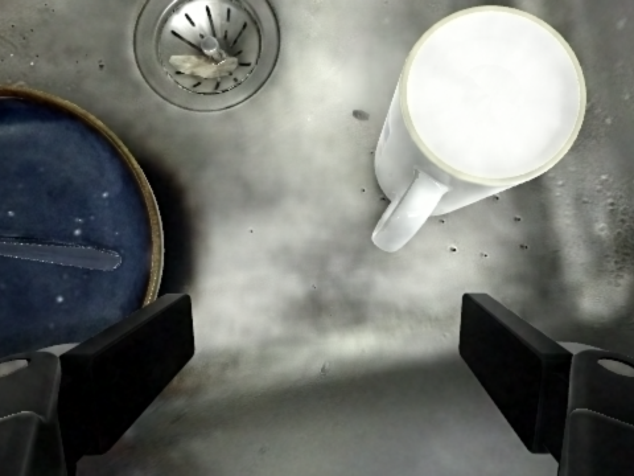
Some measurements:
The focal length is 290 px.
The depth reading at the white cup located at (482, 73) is 0.121 metres.
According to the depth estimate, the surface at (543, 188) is 0.202 metres from the camera.
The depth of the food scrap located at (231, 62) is 0.253 metres.
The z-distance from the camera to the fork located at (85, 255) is 0.205 metres.
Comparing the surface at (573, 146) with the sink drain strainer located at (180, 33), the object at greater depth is the sink drain strainer located at (180, 33).
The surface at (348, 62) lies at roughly 0.222 metres from the camera.
